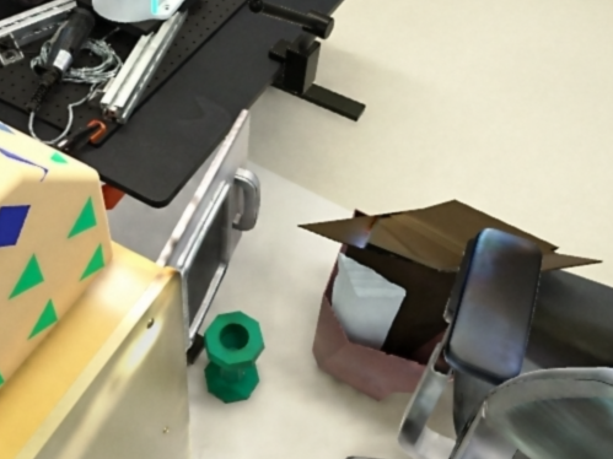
What distance is the grey cable at [90, 77] from the camera at?
A: 162.1 centimeters
B: 357.5 centimeters
C: 240.7 centimeters
D: 109.1 centimeters
D
How much distance separates the camera from the surface at [526, 356]?
A: 21.7 centimeters
B: 66.1 centimeters
C: 37.9 centimeters
D: 115.3 centimeters
D
How far away does the surface at [7, 31] sit from the point where this was shot?
A: 227.1 centimeters
B: 325.2 centimeters
C: 158.6 centimeters
D: 110.8 centimeters
D
Is the separation between the surface at [47, 454] and the camera under 60 centimeters?
A: No
B: Yes
B
